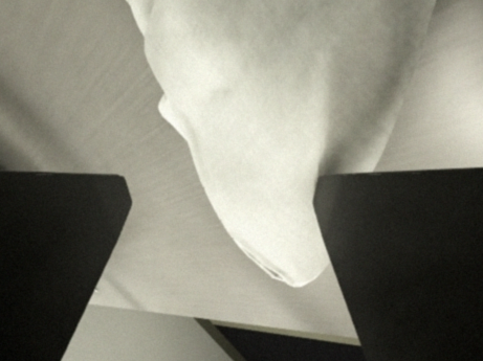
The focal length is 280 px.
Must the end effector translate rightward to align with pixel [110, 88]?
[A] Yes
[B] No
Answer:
B
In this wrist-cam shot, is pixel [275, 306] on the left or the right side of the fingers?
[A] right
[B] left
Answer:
A
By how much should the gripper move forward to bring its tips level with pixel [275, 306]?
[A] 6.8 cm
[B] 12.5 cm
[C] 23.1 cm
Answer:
A
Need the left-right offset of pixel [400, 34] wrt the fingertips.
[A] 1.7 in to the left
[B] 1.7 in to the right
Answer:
B
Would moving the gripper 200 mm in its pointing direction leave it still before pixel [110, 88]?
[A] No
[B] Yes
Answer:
A
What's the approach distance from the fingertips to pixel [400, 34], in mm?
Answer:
9 mm.
